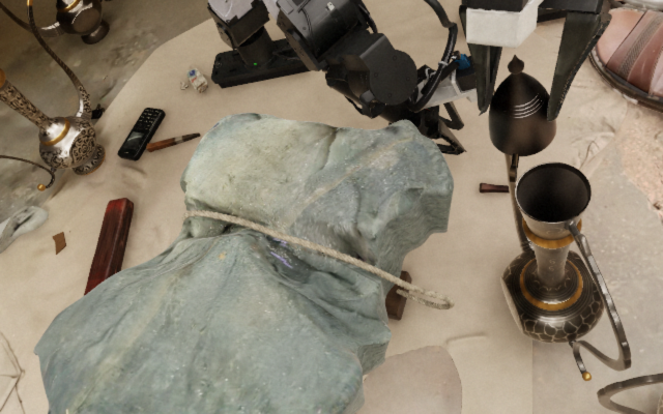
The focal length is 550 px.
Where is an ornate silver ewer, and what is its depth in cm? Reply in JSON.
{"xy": [57, 145], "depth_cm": 96.1}
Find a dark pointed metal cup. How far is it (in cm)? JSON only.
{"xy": [514, 118], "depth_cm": 38.8}
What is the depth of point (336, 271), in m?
0.51
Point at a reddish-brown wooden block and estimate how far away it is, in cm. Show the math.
Pixel: (110, 264)
Edge pixels: (97, 244), (125, 251)
Size in pixels = sqrt((125 - 97)^2 + (251 - 244)^2) = 29 px
Physical size ≈ 4.5 cm
Depth = focal length * physical size / size in pixels = 550 * 4.5 / 29 = 85.3 cm
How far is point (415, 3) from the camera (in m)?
0.98
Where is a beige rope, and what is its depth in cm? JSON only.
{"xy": [349, 259], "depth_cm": 50.5}
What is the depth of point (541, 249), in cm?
47.8
